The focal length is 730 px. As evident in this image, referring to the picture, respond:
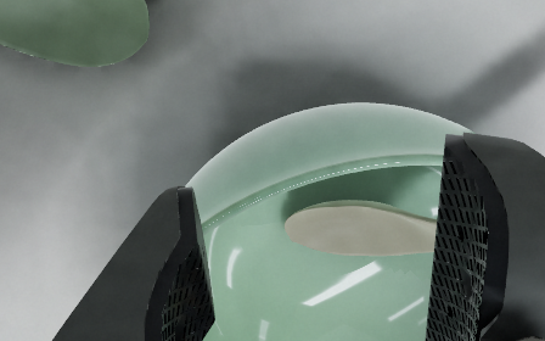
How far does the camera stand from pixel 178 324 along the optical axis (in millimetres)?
114

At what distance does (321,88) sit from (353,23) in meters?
0.025

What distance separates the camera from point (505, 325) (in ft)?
0.279

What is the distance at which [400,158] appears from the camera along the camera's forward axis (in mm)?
174

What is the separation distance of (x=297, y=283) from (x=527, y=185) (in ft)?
0.683

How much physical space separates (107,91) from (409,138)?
101mm

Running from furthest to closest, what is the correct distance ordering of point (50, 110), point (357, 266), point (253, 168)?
point (357, 266) → point (50, 110) → point (253, 168)

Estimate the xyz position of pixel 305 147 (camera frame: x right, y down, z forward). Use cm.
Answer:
(0.9, -0.6, 18.9)

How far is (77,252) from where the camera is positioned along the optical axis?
27.6cm

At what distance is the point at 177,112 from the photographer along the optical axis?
0.801 ft

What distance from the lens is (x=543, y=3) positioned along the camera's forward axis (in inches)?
9.32

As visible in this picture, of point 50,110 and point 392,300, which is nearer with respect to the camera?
point 50,110

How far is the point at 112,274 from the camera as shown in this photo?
0.110 meters

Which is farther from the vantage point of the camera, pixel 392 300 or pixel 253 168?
pixel 392 300

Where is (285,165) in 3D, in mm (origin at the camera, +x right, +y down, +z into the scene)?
(3, -1, 185)

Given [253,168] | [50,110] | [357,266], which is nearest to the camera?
[253,168]

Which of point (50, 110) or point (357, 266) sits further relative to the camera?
point (357, 266)

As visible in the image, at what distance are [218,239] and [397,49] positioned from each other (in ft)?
0.306

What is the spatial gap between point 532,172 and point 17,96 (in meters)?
0.182

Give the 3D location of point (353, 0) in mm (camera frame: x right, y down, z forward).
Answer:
(25, -52, 228)

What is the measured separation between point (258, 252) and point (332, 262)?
0.031m

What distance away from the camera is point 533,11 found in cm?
23.8

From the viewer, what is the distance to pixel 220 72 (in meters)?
0.237
